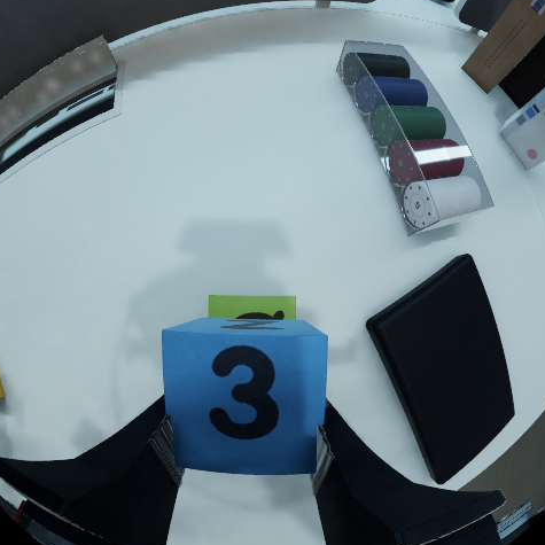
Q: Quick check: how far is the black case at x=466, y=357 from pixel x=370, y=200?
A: 6.5 in
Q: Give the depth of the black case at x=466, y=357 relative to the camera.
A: 6.8 in
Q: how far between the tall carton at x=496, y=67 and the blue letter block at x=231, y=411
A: 19.5 in
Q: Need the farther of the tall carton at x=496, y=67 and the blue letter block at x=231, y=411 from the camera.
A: the tall carton
